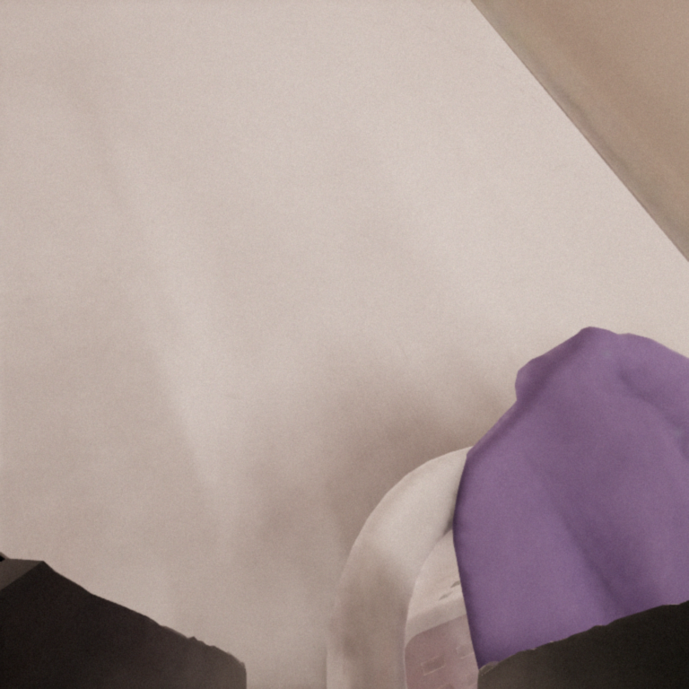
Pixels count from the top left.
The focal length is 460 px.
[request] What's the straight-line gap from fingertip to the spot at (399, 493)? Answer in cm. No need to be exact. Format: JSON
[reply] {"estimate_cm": 3}
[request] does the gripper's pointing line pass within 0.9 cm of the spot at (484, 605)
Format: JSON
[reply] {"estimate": false}
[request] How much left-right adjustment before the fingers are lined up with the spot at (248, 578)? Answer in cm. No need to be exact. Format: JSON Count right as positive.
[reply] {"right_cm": -4}
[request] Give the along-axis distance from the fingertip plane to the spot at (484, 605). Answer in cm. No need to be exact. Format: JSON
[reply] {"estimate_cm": 1}
